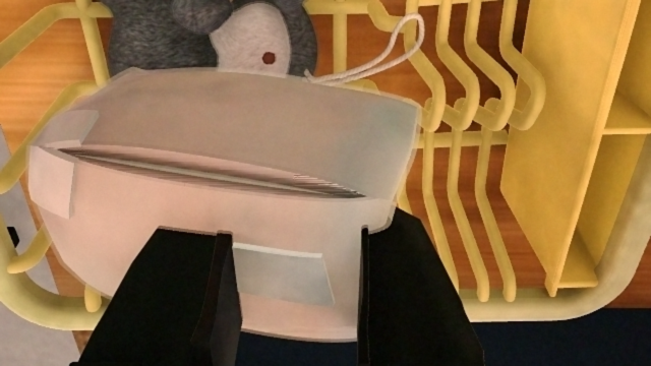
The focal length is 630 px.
[INFO] depth to the dish rack at [554, 172]: 17.5 centimeters
[INFO] the spot at [65, 168] depth (from camera): 11.5 centimeters
[INFO] farther from camera (the spot at [460, 334] vs the spot at [574, 134]): the spot at [574, 134]
[INFO] distance from camera to the spot at [145, 267]: 10.3 centimeters
[INFO] depth of the spot at [493, 350]: 24.6 centimeters
